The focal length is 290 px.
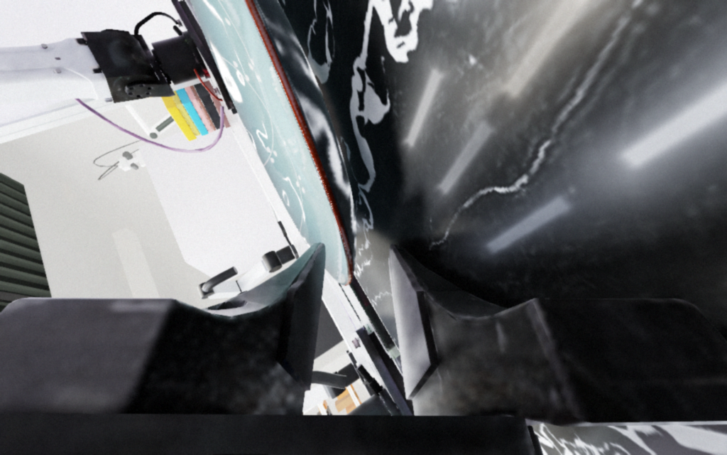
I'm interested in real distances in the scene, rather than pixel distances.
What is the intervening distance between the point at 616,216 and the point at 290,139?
0.197m

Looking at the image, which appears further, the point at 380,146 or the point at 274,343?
the point at 380,146

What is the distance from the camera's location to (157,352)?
3.2 centimetres

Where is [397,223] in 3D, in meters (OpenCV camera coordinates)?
(0.016, -0.002, 0.134)

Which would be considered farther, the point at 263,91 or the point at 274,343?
the point at 263,91

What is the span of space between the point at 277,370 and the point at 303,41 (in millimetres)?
135

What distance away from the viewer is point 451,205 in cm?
9.1

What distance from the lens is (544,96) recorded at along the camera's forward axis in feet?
0.168

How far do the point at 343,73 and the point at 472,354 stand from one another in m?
0.106

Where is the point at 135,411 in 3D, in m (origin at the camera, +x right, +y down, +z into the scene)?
(-0.023, 0.018, 0.029)

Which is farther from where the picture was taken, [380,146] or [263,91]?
[263,91]

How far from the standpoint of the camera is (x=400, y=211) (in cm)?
12.5

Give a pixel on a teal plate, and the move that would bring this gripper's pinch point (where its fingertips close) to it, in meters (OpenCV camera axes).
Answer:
(237, 34), offset (-0.079, -0.133, 0.046)

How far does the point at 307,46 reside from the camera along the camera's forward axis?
13.1cm

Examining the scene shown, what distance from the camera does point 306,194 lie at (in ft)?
0.792

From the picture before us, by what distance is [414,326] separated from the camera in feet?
0.304

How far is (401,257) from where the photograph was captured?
0.405ft

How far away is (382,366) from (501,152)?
0.291 meters
